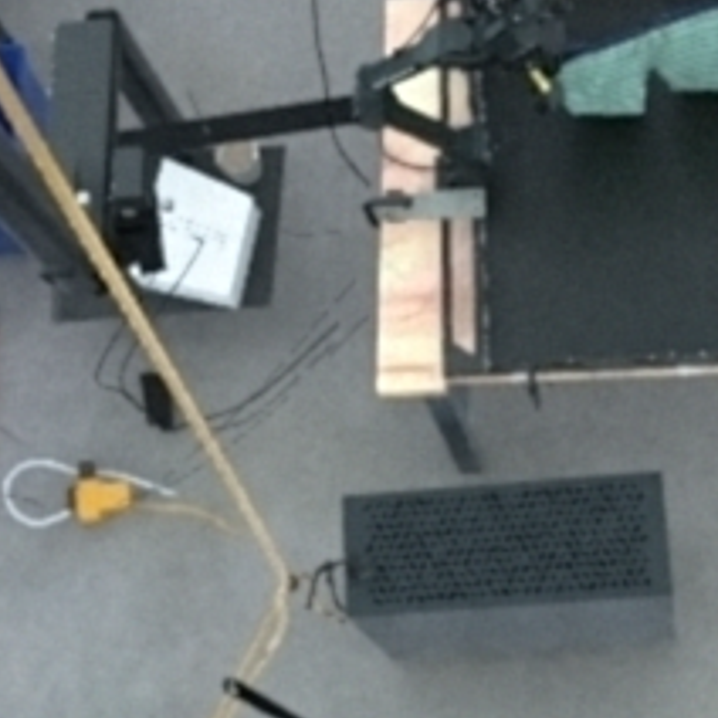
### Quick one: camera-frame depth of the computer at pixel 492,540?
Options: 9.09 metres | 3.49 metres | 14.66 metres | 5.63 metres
3.49 metres

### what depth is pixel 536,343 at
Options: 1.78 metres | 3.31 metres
3.31 metres

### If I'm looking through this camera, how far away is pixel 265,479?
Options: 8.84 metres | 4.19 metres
4.19 metres

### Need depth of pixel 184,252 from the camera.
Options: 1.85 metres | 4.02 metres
4.02 metres

